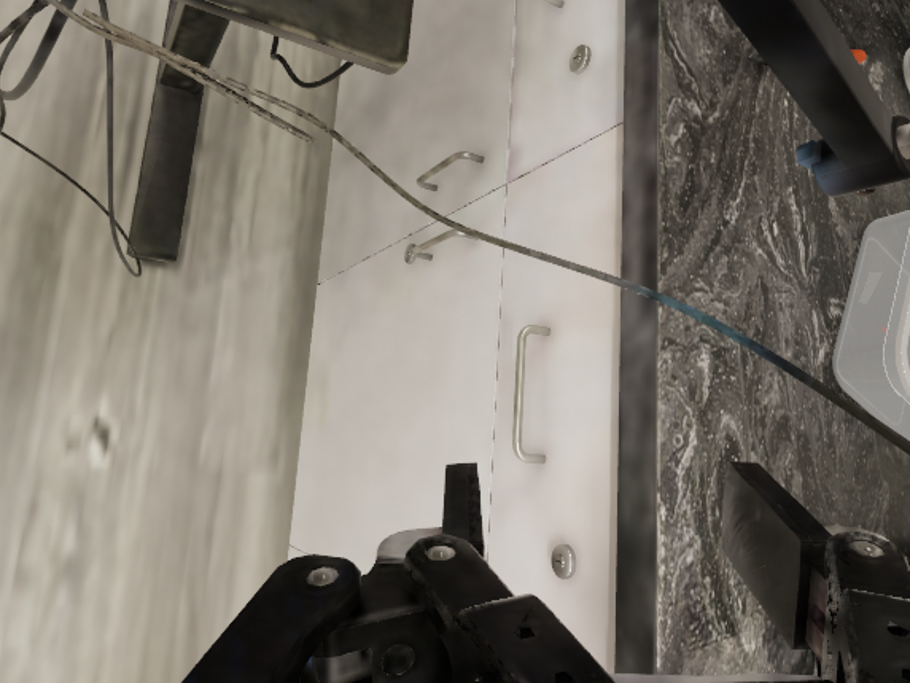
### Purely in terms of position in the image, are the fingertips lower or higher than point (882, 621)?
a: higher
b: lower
a

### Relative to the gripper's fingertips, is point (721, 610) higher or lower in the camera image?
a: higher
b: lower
b

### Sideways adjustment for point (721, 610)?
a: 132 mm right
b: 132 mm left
a

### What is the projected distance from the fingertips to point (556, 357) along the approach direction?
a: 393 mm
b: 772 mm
a

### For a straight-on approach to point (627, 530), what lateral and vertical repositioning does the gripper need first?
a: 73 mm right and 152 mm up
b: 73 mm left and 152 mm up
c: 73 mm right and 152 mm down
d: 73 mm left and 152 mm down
c

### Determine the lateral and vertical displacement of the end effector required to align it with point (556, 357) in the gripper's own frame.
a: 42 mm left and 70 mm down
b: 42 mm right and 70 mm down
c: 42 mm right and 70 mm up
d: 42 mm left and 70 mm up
b

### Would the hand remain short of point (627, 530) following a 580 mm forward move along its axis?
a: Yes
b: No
b

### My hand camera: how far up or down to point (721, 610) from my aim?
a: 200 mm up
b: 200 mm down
b

